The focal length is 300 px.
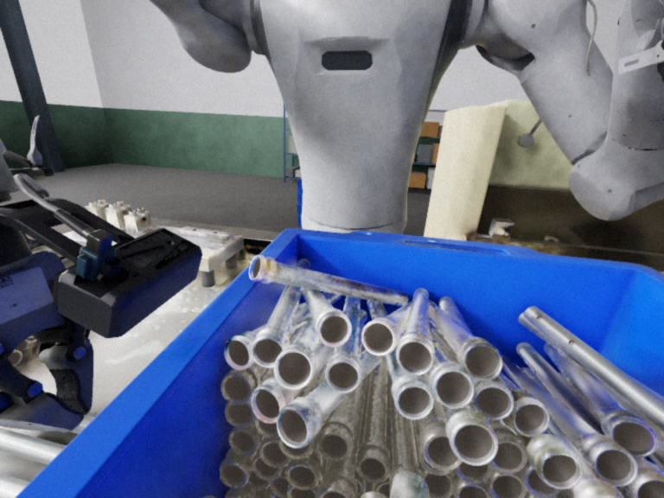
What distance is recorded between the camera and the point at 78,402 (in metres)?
0.214

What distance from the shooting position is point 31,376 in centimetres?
26.0

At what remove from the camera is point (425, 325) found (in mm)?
144

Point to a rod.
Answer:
(307, 280)

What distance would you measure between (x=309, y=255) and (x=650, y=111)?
1.174 feet

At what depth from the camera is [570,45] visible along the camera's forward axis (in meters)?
0.405

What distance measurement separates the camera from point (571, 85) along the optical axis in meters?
0.416

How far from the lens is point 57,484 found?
71 mm

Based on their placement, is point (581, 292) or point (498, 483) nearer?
point (498, 483)

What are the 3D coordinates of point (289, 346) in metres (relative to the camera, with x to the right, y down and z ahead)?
(-0.016, 0.036, 0.114)

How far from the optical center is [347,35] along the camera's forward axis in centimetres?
38.3

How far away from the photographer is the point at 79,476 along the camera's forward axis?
7.2cm

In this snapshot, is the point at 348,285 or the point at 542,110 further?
the point at 542,110

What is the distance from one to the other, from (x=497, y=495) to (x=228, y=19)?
631 millimetres

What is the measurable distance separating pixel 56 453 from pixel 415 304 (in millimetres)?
243

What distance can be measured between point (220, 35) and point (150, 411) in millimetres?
561

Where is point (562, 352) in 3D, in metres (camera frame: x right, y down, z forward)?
(0.150, 0.067, 0.198)

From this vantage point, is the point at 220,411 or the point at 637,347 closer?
the point at 220,411
